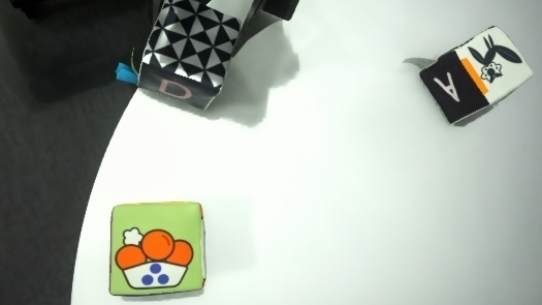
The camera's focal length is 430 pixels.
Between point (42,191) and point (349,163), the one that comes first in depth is point (349,163).
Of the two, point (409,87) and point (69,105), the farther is point (69,105).
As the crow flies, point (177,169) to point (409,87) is 312 millimeters.
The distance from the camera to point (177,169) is 459 millimeters.
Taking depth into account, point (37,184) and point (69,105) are 219 millimeters apart.
